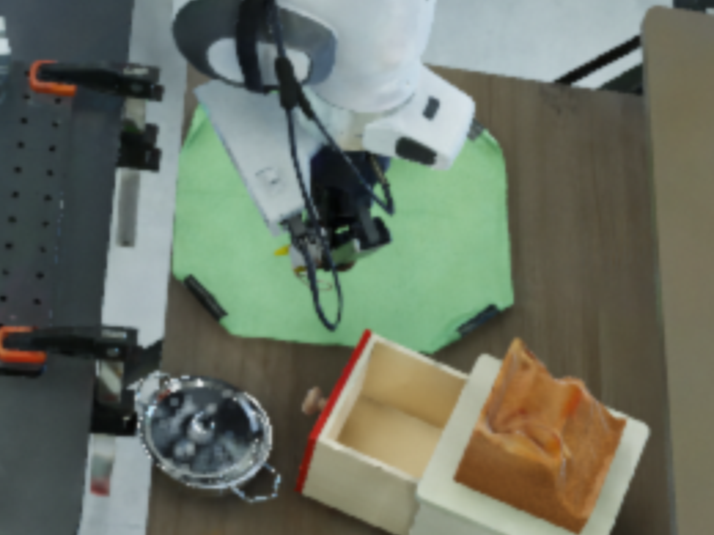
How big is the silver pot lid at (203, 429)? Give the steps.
Real size ~ 9.8 cm
Endpoints: (137, 429), (262, 429)
Size in the image = 262 - 137 = 125 px
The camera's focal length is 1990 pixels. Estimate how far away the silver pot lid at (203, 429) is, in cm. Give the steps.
Distance from the camera = focal length * real size / size in the image = 1990 * 9.8 / 125 = 156.0 cm
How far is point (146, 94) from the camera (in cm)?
167.1
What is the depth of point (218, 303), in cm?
168.9
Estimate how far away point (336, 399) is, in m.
1.565
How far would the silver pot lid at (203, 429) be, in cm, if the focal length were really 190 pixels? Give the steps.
Distance from the camera = focal length * real size / size in the image = 190 * 9.8 / 125 = 14.9 cm
